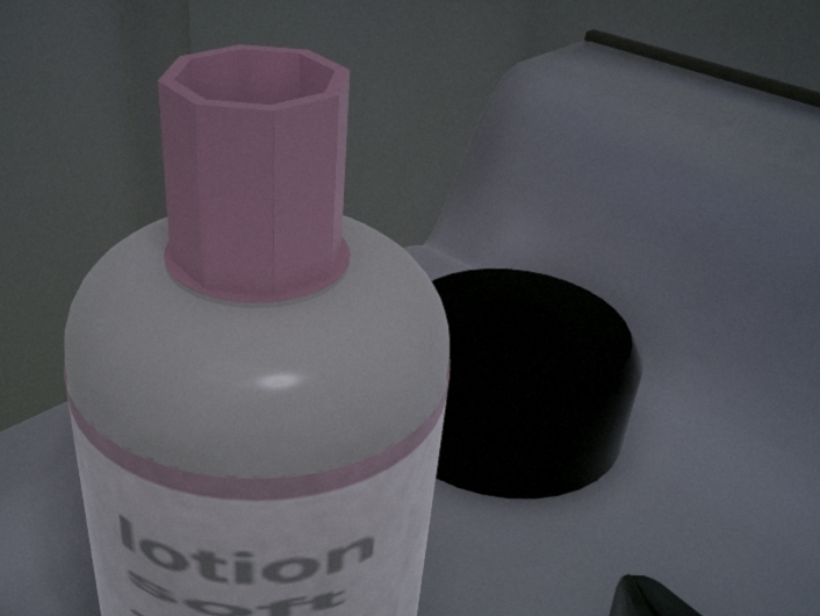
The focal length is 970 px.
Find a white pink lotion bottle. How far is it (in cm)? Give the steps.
Pixel: (225, 514)
Edges: (67, 394), (447, 394)
Apparent span = 447 - 67 = 380 px
Physical span: about 4.0 cm
Distance from the camera = focal length * physical span / apparent span = 970 * 4.0 / 380 = 10.2 cm
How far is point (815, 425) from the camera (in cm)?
20.1
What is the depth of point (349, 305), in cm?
9.8
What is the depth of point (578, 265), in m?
0.237
